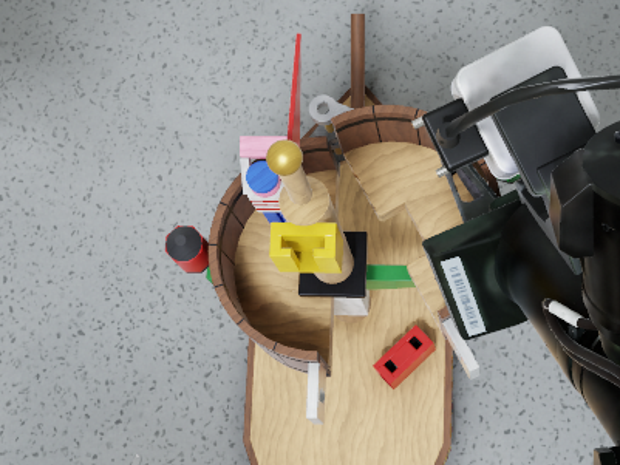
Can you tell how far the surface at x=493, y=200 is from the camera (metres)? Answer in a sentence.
It's 0.554 m away.
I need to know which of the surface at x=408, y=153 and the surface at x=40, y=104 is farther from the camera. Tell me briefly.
The surface at x=40, y=104, by depth.
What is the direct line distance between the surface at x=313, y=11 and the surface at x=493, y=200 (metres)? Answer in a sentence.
That's roughly 0.309 m.
